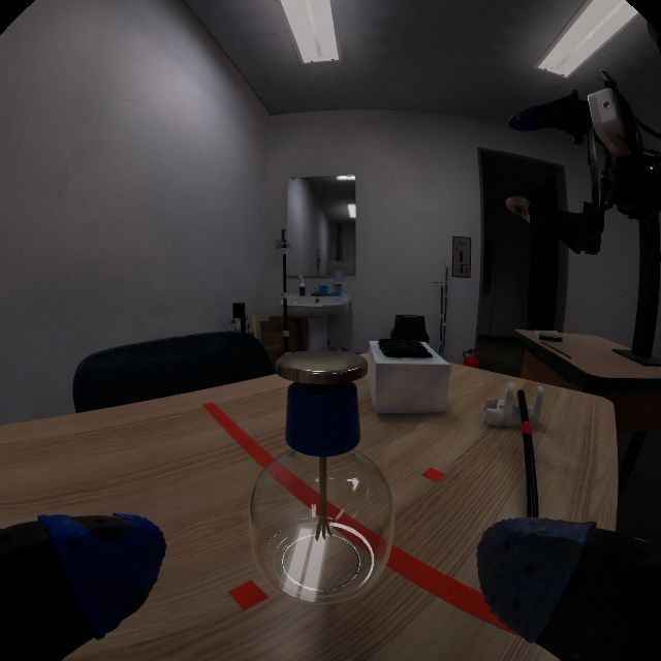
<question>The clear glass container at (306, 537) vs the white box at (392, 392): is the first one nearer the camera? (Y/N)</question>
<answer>Y.</answer>
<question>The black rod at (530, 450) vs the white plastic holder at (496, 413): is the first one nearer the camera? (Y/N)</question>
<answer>Y.</answer>
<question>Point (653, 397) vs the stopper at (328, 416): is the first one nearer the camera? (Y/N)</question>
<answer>N.</answer>
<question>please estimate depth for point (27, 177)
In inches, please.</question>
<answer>The camera is separated from point (27, 177) by 19.1 inches.</answer>
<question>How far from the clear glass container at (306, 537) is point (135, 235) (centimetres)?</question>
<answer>The distance of point (135, 235) from the clear glass container at (306, 537) is about 131.3 centimetres.</answer>
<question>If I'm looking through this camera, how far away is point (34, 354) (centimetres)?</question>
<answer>Along the camera's viewing axis, point (34, 354) is 60.4 centimetres out.</answer>
